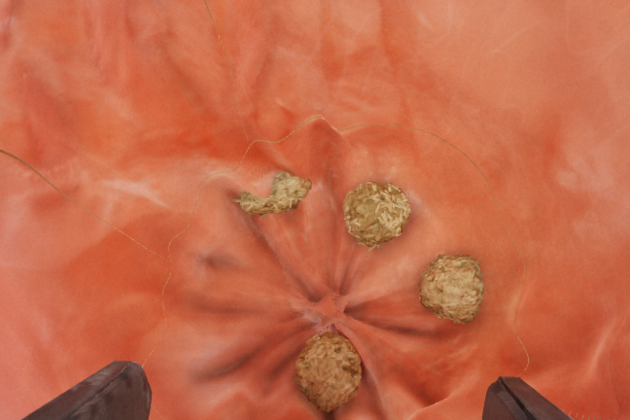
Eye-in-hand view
How far is it from the fingertips to the spot at x=513, y=278?
[A] 13 cm
[B] 27 cm
[B]
Say whether the spot at x=281, y=147 is left of the gripper.
[A] No
[B] Yes
[B]
